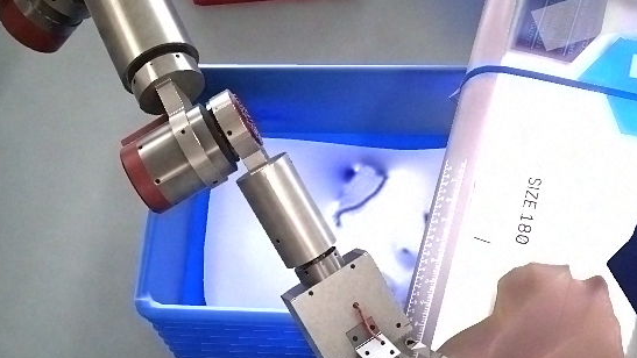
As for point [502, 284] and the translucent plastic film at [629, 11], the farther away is the translucent plastic film at [629, 11].
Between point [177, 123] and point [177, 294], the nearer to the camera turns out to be point [177, 123].
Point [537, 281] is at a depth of 1.011 metres.
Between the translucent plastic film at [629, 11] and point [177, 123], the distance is 0.617 metres.
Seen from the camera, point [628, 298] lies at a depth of 1.037 metres.
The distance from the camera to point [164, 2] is 0.916 metres.
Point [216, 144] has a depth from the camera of 0.844 metres.
